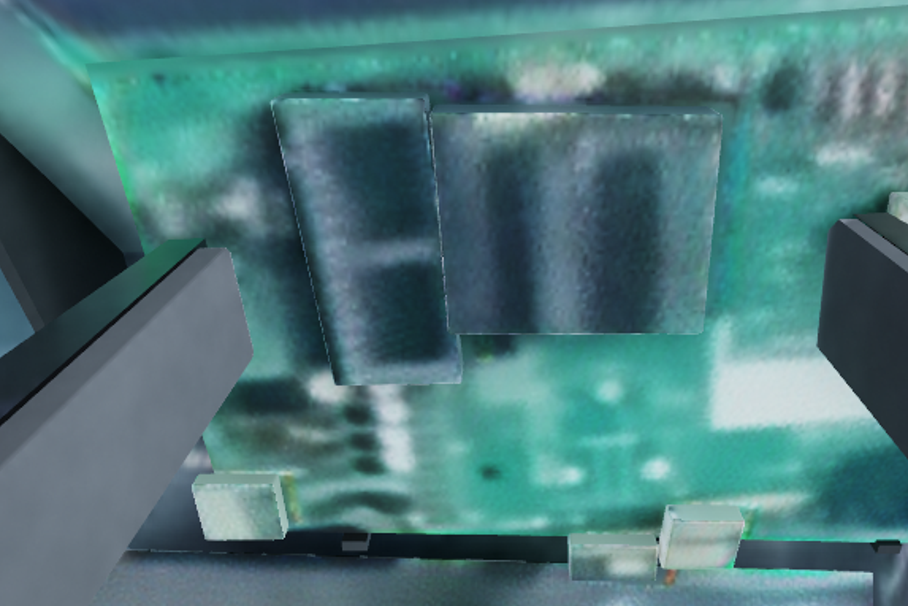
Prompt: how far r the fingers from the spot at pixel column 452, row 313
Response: 1.5 centimetres

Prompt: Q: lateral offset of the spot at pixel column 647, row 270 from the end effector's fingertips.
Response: 1.5 centimetres right

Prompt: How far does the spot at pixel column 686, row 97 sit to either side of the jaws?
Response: 1.9 centimetres right

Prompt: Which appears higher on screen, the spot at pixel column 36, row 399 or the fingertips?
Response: the fingertips

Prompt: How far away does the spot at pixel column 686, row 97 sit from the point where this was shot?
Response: 8.3 centimetres

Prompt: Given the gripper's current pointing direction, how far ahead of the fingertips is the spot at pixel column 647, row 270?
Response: 0.8 centimetres

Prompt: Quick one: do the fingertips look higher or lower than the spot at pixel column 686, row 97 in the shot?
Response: lower

